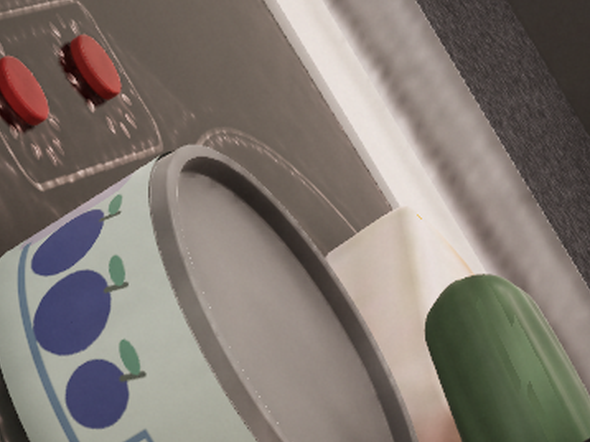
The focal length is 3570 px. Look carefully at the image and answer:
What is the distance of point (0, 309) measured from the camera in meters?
0.484

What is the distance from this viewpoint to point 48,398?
47.3 cm

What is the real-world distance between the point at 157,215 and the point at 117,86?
0.101 m

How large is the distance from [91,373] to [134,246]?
0.059 feet

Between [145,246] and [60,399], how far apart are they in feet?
0.076

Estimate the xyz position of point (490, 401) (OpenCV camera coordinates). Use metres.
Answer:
(0.027, 0.025, 0.488)

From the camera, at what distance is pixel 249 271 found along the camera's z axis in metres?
0.500

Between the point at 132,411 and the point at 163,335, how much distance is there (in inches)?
0.43

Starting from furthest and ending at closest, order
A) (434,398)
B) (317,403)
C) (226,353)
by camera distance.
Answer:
(434,398) > (317,403) > (226,353)

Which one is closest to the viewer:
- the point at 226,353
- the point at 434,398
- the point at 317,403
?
the point at 226,353

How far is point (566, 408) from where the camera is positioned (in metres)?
0.486

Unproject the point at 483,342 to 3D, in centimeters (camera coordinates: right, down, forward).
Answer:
(2.6, 1.7, 49.2)

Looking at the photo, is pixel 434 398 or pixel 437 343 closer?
pixel 437 343

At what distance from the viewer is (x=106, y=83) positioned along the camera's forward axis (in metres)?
0.571

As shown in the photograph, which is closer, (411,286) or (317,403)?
(317,403)

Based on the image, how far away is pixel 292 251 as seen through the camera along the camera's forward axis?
0.521 m

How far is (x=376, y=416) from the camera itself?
1.691 feet

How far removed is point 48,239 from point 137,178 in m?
0.015

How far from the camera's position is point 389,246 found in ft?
2.025

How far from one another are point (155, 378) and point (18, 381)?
2.0 centimetres

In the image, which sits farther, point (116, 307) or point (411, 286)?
point (411, 286)

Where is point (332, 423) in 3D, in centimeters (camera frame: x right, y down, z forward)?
(0.5, 2.8, 49.6)

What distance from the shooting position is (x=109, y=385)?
47.0cm
